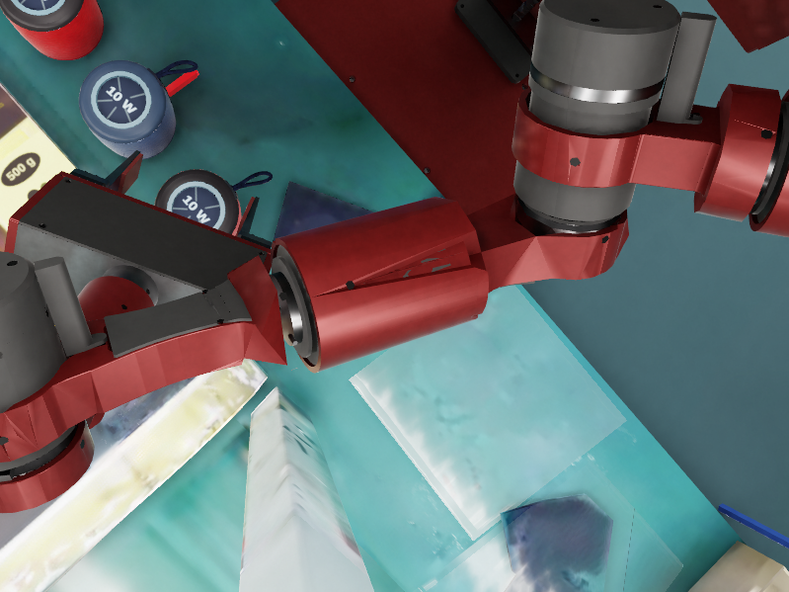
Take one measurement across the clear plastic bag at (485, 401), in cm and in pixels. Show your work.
Actual span: about 20.8 cm
Endpoints: (410, 460), (562, 342)
Span in pixels = sqrt((562 - 410)^2 + (460 - 342)^2) = 192 px
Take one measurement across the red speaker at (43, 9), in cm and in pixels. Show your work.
Actual span: about 9.0 cm
Endpoints: (0, 9), (100, 9)
Span in pixels = 100 - 0 = 100 px
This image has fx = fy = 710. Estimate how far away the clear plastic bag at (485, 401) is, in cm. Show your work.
Depth = focal length * actual span / span in pixels = 710 * 20.8 / 192 = 76.9 cm
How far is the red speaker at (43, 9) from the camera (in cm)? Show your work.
Depth = focal length * actual span / span in pixels = 710 * 9.0 / 100 = 63.9 cm
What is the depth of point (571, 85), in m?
0.336
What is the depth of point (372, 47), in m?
1.177
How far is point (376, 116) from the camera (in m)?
1.177
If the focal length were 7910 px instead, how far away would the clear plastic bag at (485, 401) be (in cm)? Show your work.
Depth = focal length * actual span / span in pixels = 7910 * 20.8 / 192 = 856.9 cm
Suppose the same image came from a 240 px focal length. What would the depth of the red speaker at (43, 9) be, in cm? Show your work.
Depth = focal length * actual span / span in pixels = 240 * 9.0 / 100 = 21.6 cm
